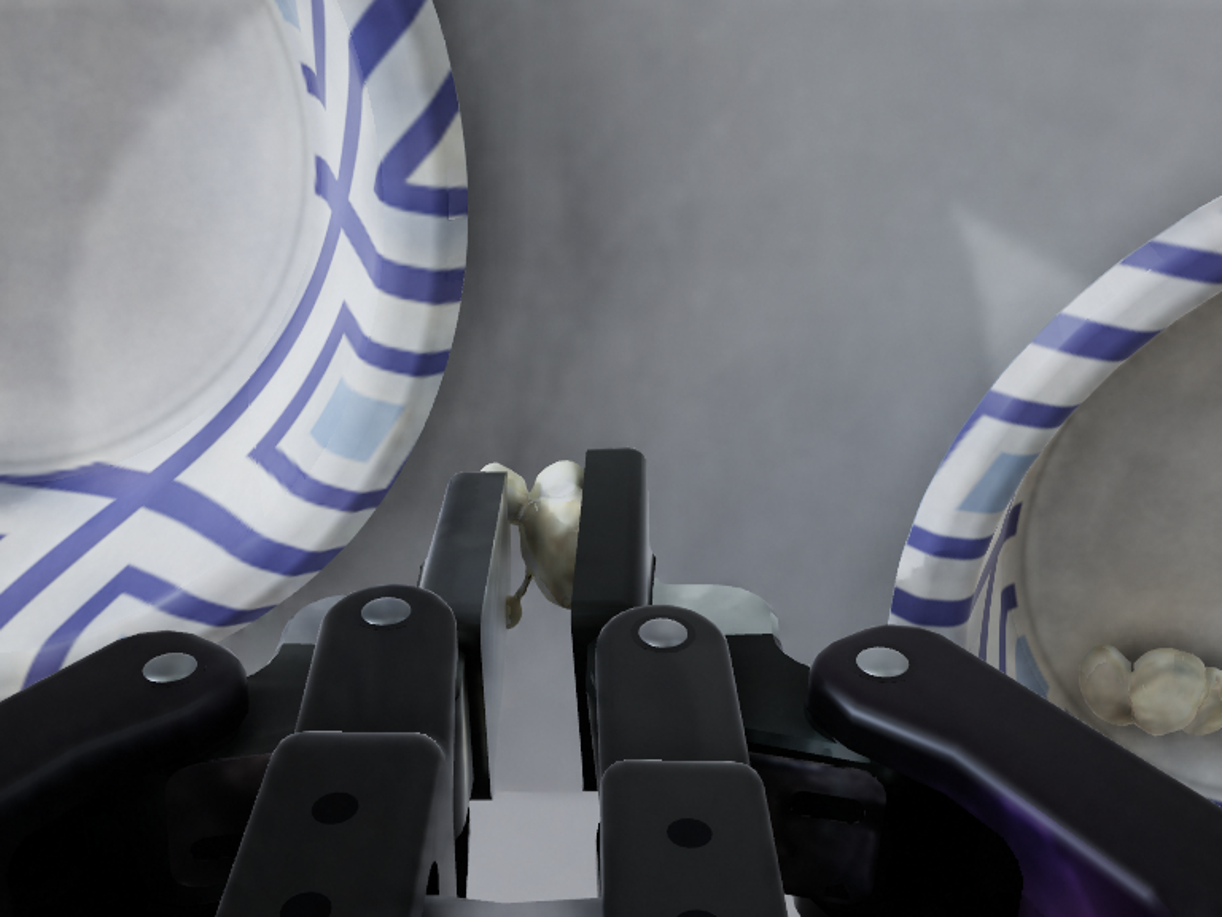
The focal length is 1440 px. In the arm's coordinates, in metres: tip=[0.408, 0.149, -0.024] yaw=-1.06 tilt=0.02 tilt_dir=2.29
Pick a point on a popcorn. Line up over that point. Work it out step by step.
Popcorn: pixel (1175, 694)
Spot straight below the gripper: (572, 353)
Error right in the picture ≈ 0.096 m
Error up in the picture ≈ -0.053 m
Picture right, in the arm's axes = (cos(yaw), sin(yaw)) = (cos(-1.06), sin(-1.06)) = (0.489, -0.872)
Picture up, in the arm's axes = (-sin(yaw), cos(yaw)) = (0.872, 0.489)
Move = error right × picture right + error up × picture up = 0.096 × (0.489, -0.872) + (-0.053) × (0.872, 0.489) = (0.001, -0.110) m
Goal = tip + move = (0.408, 0.149) + (0.001, -0.110) = (0.409, 0.039) m
Length of the move = √(0.001² + (-0.110)²) = 0.110 m
Already lined up (within 0.02 m)? 0.110 ≥ 0.02, so no
